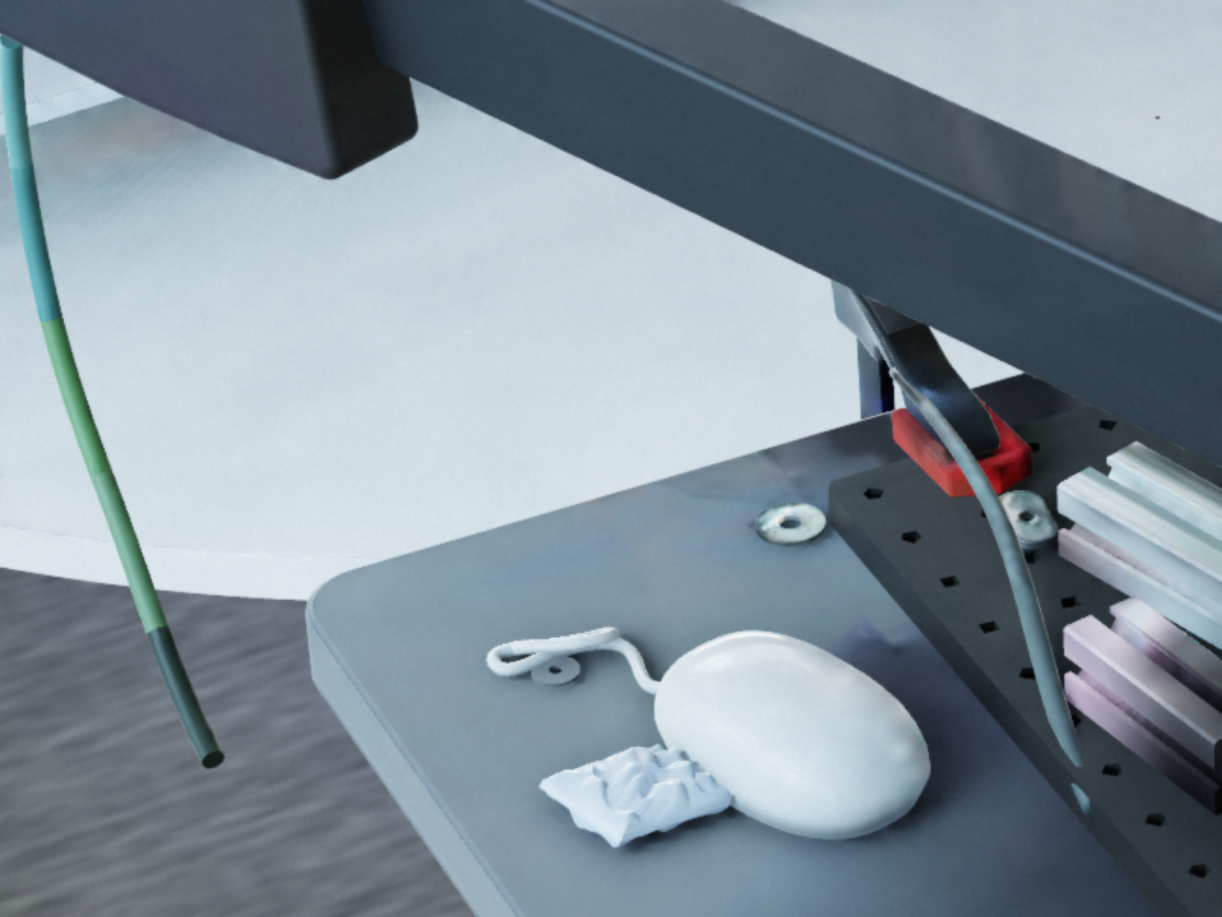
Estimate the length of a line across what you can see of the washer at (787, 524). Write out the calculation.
True size ≈ 2.1 cm
Opposite edges: (754, 524), (825, 524)
Size in the image = 825 - 754 = 71 px
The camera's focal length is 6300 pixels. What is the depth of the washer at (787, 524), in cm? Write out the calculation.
Distance from the camera = focal length · true size / size in the image = 6300 · 2.1 / 71 = 186.3 cm
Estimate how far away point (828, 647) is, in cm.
179.8
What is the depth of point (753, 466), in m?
1.877
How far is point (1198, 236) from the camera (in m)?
1.205
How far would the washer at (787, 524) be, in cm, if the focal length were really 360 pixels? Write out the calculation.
Distance from the camera = focal length · true size / size in the image = 360 · 2.1 / 71 = 10.6 cm
